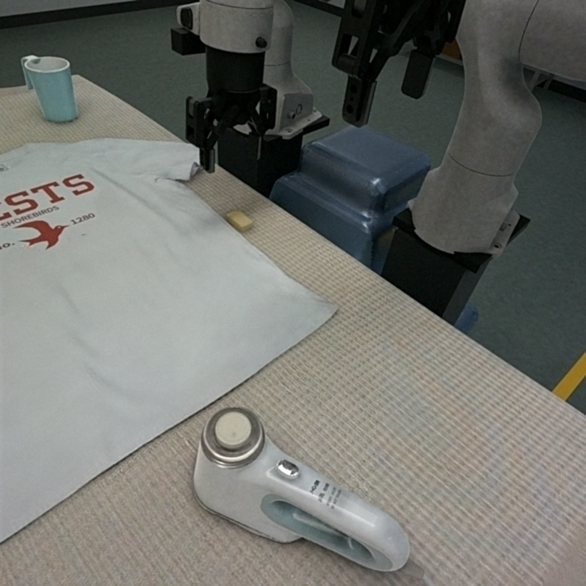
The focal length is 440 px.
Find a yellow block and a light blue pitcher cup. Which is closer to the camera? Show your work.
Yellow block: pixel (245, 225), depth ≈ 73.2 cm
Light blue pitcher cup: pixel (60, 99), depth ≈ 89.9 cm
Depths: 73.2 < 89.9
Closer to the camera: yellow block
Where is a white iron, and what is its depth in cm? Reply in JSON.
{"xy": [294, 490], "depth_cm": 37.2}
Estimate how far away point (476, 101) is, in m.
0.607
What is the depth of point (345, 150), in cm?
91.2
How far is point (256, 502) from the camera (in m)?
0.398
